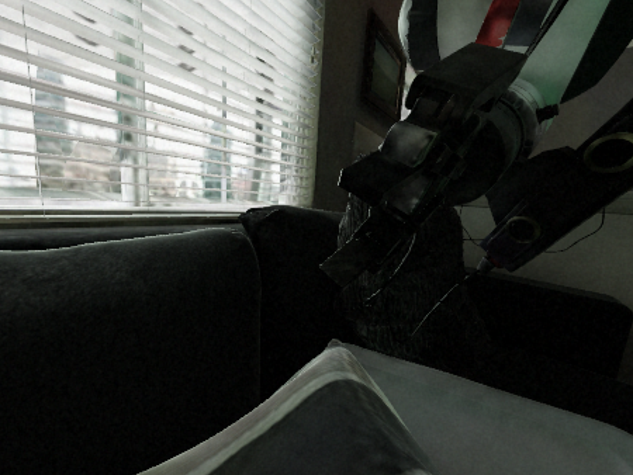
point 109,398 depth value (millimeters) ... 231
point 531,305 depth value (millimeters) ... 741
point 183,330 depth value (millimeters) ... 303
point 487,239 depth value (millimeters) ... 227
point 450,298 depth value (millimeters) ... 447
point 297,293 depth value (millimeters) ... 503
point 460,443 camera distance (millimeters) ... 288
